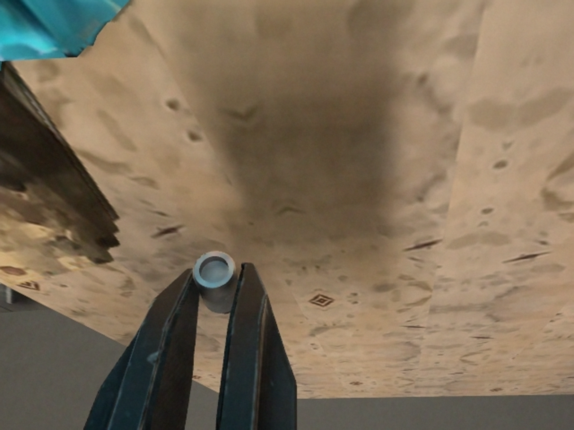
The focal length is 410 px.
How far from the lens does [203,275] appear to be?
0.113m

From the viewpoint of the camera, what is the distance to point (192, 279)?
115 mm

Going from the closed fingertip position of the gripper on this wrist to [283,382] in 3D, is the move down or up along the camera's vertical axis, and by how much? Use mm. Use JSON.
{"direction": "down", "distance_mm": 21}

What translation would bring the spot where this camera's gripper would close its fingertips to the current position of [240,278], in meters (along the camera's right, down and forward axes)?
(0.007, 0.002, -0.011)

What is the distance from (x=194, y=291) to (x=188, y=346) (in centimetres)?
1.5

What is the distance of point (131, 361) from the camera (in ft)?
0.281

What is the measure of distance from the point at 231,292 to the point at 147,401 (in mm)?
40

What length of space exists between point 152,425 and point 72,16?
3.35 inches

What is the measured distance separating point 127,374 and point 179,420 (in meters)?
0.023

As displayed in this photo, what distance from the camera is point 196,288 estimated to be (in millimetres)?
118

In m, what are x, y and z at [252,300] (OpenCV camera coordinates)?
(-0.008, 0.021, 0.099)

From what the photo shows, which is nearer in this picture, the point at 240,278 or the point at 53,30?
the point at 53,30

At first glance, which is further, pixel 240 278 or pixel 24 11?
pixel 240 278

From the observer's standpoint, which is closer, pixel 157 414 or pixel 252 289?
pixel 157 414

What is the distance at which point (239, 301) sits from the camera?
0.324 ft

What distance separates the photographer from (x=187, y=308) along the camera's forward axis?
0.107m

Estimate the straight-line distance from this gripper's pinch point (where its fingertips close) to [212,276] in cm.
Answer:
1.0

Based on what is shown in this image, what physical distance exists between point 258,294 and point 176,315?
0.021 metres

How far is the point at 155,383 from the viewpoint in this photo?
0.083 metres

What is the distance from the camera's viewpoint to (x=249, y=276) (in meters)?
0.111

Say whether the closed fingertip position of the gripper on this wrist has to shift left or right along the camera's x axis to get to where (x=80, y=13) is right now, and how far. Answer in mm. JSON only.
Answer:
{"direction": "left", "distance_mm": 23}

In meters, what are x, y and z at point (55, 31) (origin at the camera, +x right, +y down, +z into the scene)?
(-0.051, -0.040, 0.089)

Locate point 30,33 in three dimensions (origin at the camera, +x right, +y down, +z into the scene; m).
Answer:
(-0.056, -0.040, 0.089)

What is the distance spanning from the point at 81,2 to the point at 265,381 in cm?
8.8

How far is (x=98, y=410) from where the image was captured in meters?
0.084
